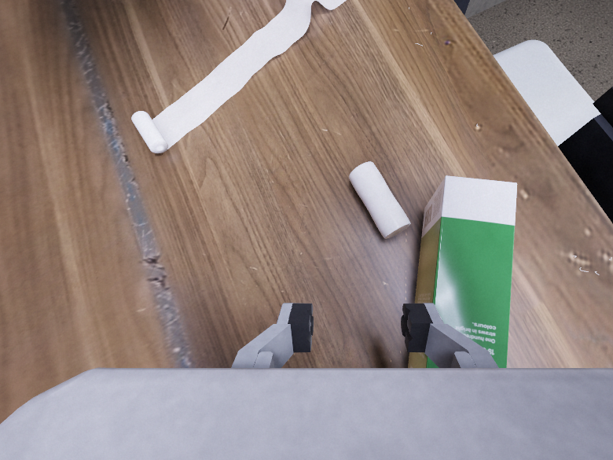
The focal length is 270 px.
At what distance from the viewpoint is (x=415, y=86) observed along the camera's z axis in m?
0.324

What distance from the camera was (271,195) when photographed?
32.7 cm

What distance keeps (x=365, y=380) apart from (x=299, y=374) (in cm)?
2.1

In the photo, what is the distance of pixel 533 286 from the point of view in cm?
23.9

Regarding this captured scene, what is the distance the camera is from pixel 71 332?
0.335m

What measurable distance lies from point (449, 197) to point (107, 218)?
1.266 ft

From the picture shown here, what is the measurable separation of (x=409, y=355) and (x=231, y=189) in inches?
10.62

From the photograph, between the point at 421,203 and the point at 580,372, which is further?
the point at 421,203

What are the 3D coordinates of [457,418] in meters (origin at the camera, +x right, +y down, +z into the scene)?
(0.042, 0.051, 0.064)

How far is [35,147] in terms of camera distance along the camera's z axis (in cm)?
41.7

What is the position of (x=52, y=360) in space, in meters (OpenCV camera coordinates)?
(-0.275, 0.148, 0.331)

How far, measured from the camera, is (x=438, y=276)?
0.192 metres

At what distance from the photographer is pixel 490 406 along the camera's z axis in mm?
66

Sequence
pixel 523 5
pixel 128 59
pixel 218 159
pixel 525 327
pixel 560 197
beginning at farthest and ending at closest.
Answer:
1. pixel 523 5
2. pixel 128 59
3. pixel 218 159
4. pixel 560 197
5. pixel 525 327

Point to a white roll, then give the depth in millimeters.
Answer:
(369,177), 276 millimeters

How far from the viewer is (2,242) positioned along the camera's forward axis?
38.7 cm

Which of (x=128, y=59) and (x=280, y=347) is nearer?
(x=280, y=347)

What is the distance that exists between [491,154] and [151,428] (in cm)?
35.3
